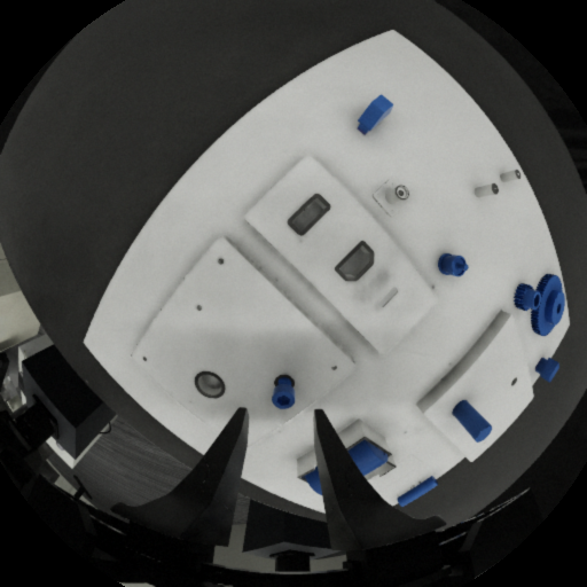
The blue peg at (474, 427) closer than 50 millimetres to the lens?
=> no
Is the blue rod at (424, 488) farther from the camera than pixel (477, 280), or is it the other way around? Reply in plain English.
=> Checking the blue rod at (424, 488) against pixel (477, 280), the farther from the camera turns out to be the blue rod at (424, 488).
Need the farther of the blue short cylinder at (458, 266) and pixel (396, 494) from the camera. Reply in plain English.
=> Ranking the blue short cylinder at (458, 266) and pixel (396, 494) by depth, the farther comes out as pixel (396, 494).
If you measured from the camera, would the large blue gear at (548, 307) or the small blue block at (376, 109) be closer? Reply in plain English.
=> In the depth comparison of the large blue gear at (548, 307) and the small blue block at (376, 109), the closer one is the small blue block.
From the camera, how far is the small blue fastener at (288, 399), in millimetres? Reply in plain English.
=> Looking through the camera, the small blue fastener at (288, 399) is about 124 millimetres away.
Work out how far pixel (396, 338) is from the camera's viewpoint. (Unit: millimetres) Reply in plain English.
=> From the viewpoint of this photo, pixel (396, 338) is 131 millimetres away.
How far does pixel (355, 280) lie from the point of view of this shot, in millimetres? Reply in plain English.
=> Pixel (355, 280) sits 124 millimetres from the camera.
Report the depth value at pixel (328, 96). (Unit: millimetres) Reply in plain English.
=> The distance between the camera and pixel (328, 96) comes out to 110 millimetres.
